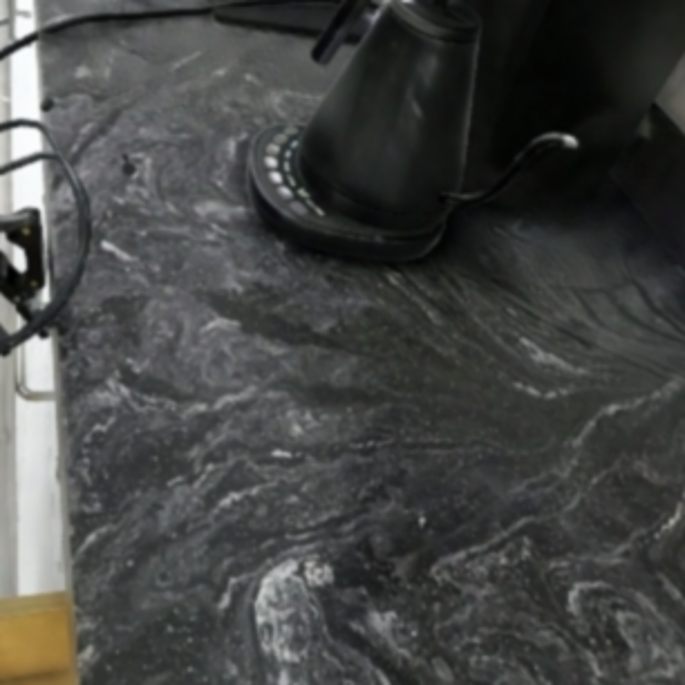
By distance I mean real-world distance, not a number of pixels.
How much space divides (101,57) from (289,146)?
0.222 meters

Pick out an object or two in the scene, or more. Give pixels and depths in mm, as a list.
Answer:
- black gooseneck kettle (374, 166): 683 mm
- kettle lid (426, 10): 640 mm

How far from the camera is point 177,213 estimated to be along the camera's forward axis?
2.312 feet

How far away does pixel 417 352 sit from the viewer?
2.188 feet

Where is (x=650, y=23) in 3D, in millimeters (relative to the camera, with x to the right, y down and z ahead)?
(269, -279, 732)

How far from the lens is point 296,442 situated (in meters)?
0.573

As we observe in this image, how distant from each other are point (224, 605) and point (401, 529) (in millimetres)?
122

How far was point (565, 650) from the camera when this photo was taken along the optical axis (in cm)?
51.8

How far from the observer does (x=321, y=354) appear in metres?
0.636

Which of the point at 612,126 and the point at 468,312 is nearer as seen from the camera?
the point at 468,312

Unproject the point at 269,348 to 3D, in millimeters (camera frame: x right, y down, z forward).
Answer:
(-51, 3, 627)

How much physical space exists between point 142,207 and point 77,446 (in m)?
0.241

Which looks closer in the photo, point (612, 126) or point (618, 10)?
point (618, 10)

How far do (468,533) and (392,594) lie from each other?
73 mm

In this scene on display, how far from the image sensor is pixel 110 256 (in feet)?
2.127

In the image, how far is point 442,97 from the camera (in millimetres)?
660

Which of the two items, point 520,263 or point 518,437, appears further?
point 520,263

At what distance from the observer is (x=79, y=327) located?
59.1cm
